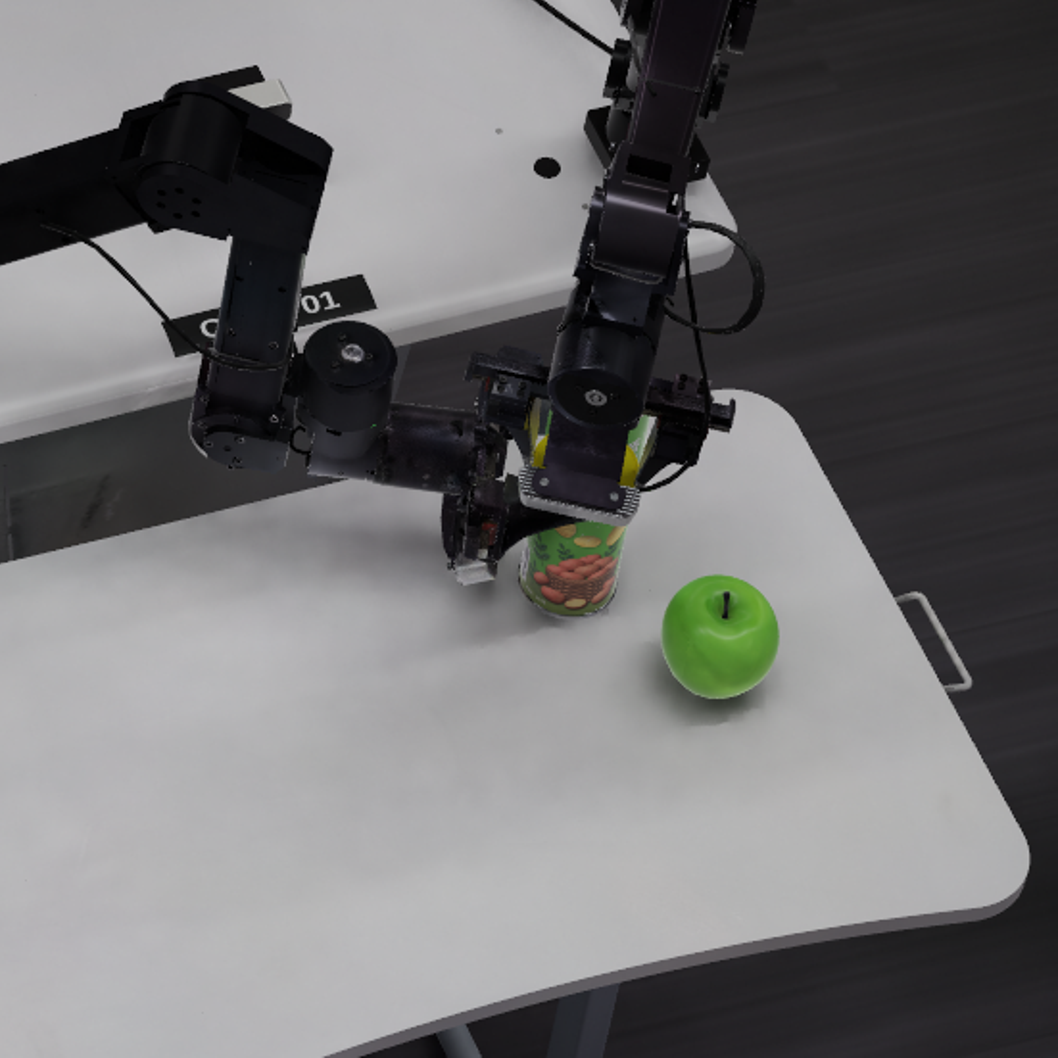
Wider than 0.1 m? I mean the green apple.
[A] Yes [B] No
B
I'd like the distance from the camera to the green apple.
[A] 2.29 m [B] 4.61 m [C] 1.14 m
B
